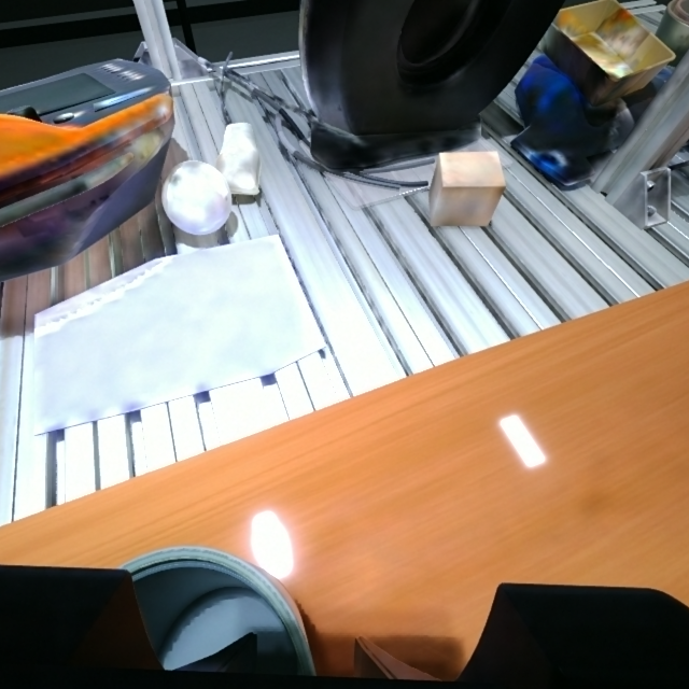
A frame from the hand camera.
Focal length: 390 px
How far to go forward till I'm level with the wooden cube? No need to be exact. Reply in plain English.
Answer:
23 cm from the fingertips.
What three-part shift, in the hand's frame, reaches the point at column 311, row 243? No need to be exact. Reply in plain English.
Answer:
It needs 0 cm right, 14 cm up and 23 cm forward.
What's the along-axis gap between the gripper tips and the point at column 14, row 206? No need to be exact. Reply in plain English.
Answer:
Approximately 12 cm.
sideways + vertical offset from gripper axis to the wooden cube
No need to be exact. Reply in plain English.
Answer:
Shift it 13 cm right and 19 cm up.
Is the point at column 14, row 206 located on the left relative to the gripper in this image? Yes or no?
Answer:
yes
